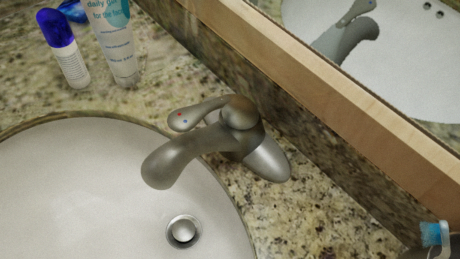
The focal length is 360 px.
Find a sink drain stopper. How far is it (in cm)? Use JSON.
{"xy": [188, 228], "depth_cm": 56.1}
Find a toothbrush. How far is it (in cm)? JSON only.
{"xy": [437, 231], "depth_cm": 23.5}
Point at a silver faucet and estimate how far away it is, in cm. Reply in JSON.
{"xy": [205, 139], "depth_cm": 39.4}
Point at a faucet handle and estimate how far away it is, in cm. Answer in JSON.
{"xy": [243, 111], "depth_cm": 39.3}
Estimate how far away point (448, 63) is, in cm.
27.1
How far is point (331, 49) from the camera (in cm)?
35.5
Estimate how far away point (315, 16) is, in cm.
34.8
